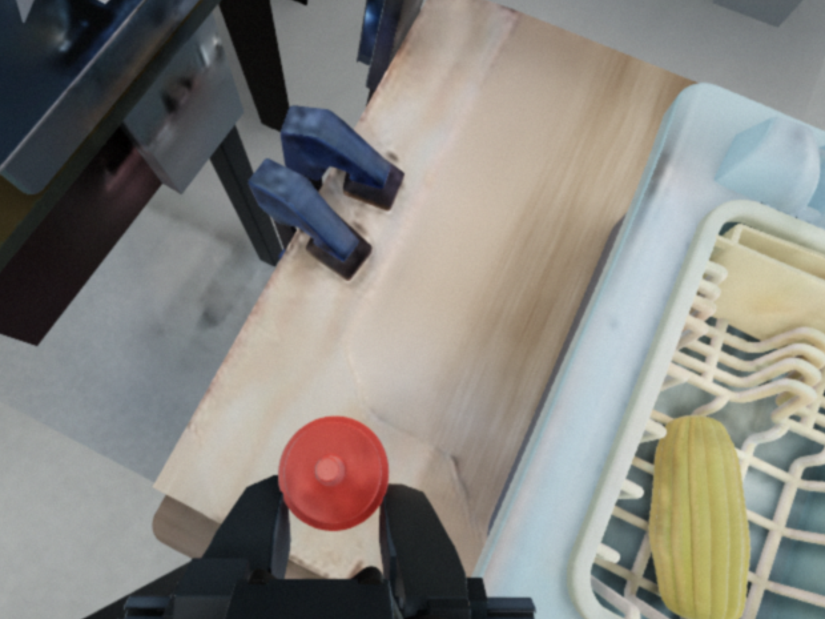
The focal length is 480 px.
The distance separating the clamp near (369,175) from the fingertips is 0.21 m.
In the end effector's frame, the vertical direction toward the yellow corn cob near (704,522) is down.
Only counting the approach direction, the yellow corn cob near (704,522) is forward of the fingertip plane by 0.03 m.
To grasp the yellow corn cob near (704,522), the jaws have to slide right.
